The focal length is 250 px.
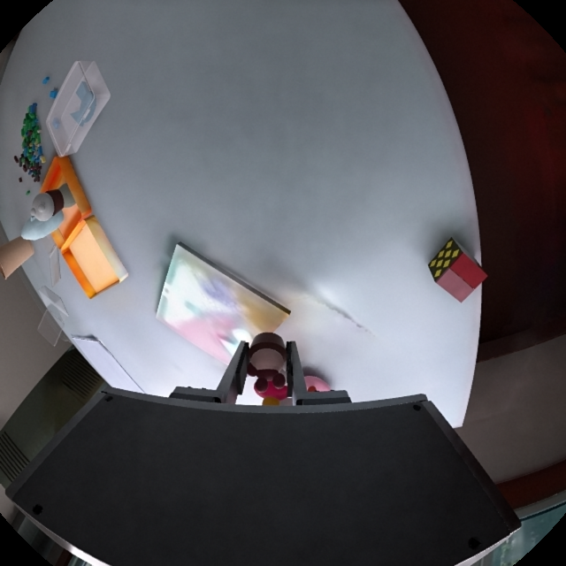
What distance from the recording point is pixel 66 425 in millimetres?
66

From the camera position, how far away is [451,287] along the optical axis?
0.148 metres

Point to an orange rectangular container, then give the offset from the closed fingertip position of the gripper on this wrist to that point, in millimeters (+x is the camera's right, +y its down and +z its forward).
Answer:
(82, 239), offset (-269, -118, 71)

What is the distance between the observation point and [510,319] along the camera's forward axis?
883mm

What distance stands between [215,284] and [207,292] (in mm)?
16

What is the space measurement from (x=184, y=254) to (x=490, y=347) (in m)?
1.418

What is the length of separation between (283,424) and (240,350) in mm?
97

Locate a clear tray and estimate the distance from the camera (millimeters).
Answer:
[82, 103], 136 millimeters

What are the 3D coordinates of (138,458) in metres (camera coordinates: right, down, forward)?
(-0.051, 0.062, 0.063)

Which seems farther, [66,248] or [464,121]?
[464,121]

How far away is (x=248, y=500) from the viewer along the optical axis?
0.177 ft

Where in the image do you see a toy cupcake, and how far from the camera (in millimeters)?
[271, 347], 185 millimeters

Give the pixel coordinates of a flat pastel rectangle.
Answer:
(207, 295)

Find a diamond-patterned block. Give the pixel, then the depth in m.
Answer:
(451, 267), 0.140 m

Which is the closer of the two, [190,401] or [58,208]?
[190,401]

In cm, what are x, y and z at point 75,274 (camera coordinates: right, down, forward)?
(-32.4, -1.3, 29.9)

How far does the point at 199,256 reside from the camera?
0.737 ft

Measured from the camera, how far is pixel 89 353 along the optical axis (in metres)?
0.521

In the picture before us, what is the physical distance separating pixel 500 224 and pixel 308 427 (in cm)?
108.1

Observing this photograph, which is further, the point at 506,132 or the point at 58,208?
the point at 506,132

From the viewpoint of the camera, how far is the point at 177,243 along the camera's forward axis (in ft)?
0.725

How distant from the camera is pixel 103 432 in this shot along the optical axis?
2.76 inches
